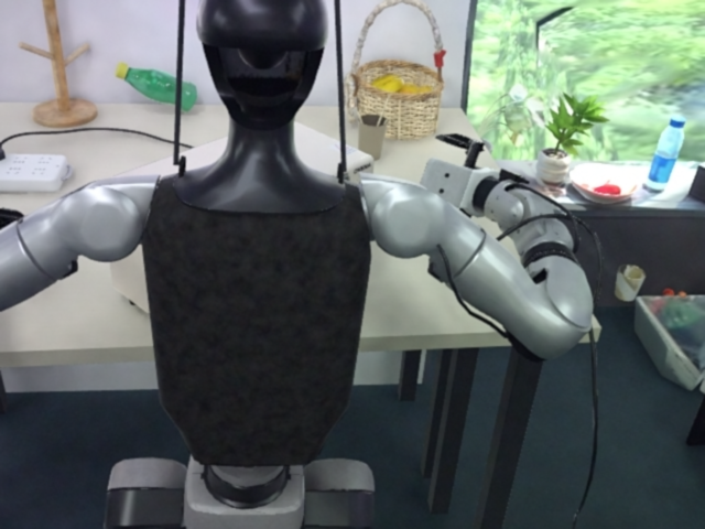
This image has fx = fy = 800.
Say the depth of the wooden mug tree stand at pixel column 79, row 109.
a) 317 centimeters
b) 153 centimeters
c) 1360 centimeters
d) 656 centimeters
b)
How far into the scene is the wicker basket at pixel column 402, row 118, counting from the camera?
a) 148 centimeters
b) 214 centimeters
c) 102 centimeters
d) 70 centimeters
a)
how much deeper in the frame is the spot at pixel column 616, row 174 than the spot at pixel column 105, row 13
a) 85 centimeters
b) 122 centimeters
a)
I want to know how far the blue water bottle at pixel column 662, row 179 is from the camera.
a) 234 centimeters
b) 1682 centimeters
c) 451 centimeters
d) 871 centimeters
a)
